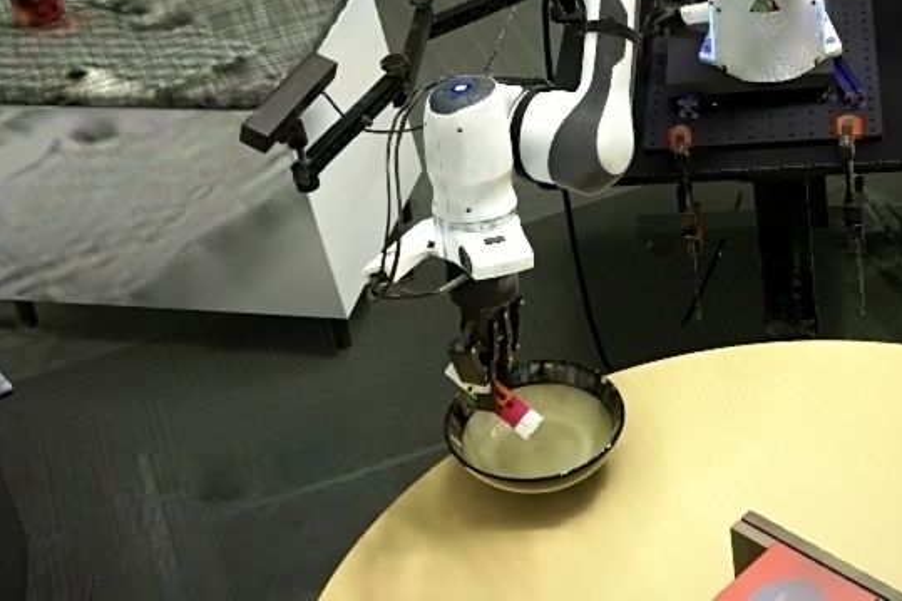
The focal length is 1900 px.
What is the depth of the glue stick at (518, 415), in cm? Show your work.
Actual size ≈ 5.2 cm
Edge pixels: (497, 398), (535, 429)
Size in pixels = sqrt((535 - 497)^2 + (429 - 398)^2) = 49 px
Distance from the camera = focal length * actual size / size in pixels = 1900 * 5.2 / 49 = 201.6 cm
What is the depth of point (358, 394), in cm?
340.7
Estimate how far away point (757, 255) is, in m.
3.550
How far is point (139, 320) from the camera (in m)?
3.703
